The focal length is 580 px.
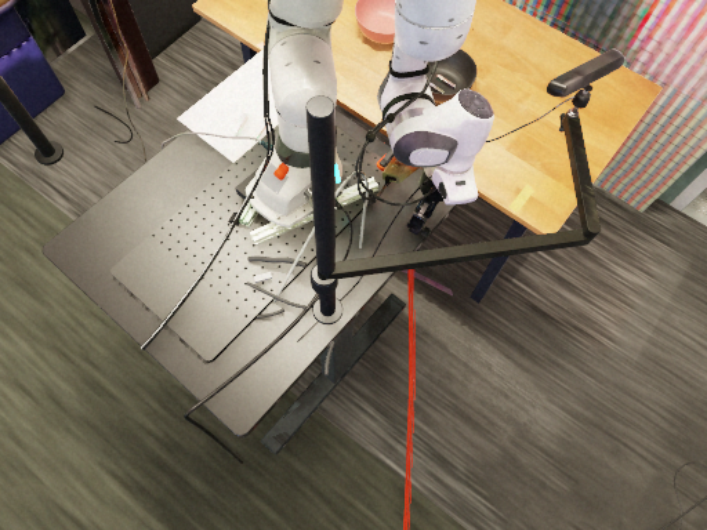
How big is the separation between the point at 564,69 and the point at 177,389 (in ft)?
5.080

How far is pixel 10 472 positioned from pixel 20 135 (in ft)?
4.321

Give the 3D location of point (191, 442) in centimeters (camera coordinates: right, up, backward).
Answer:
(-52.3, -57.2, -185.9)

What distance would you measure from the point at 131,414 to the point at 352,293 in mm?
1071

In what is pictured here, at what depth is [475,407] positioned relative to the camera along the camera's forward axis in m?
1.930

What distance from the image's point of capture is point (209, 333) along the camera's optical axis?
3.838 feet

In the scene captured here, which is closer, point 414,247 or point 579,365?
point 414,247

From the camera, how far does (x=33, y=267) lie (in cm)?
209.8

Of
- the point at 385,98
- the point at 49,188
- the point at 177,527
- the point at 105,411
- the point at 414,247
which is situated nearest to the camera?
the point at 385,98

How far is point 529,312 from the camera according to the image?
207.8 cm

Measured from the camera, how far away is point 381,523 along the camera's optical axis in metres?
1.774

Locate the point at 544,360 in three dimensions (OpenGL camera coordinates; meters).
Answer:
(0.665, -0.334, -2.005)

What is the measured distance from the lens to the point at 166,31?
2.491 m

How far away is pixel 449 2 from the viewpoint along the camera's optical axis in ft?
2.430

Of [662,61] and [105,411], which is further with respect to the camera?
[105,411]

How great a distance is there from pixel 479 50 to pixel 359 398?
1144mm

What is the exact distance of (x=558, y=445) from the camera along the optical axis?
1.887m

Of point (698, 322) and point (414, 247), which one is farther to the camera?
point (698, 322)

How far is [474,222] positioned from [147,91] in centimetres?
146.7

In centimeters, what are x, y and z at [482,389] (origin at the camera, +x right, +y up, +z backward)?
(43.8, -42.4, -195.6)

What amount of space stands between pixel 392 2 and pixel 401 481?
4.740 feet

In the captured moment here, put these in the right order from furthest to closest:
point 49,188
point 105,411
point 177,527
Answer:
point 49,188 → point 105,411 → point 177,527

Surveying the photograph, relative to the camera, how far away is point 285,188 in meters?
1.182
